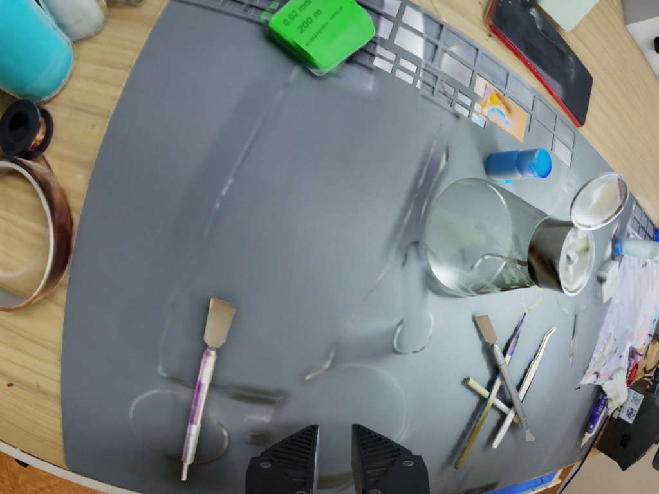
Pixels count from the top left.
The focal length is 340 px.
From where the picture was taken, the grey metal paste scraper @ (485, 321) is about 221 mm away.
The distance separating the purple handled paste scraper @ (221, 329) and the green square box @ (327, 25) is roughly 177 mm.
Of the two, the green square box @ (327, 25) and point (532, 116), the farther is point (532, 116).
As far as I can tell, the brown tape roll @ (56, 264) is 132 mm from the camera.
A straight line from the brown tape roll @ (56, 264) to the glass alcohol dispenser bottle @ (513, 234) would be 236 mm long.
Going straight from point (540, 406) to the grey metal paste scraper @ (485, 321) covers 173 mm.
Taking depth into account, point (425, 451) and point (83, 377) are 261 mm apart.
The photo places the glass alcohol dispenser bottle @ (513, 234) at a depth of 154 mm.
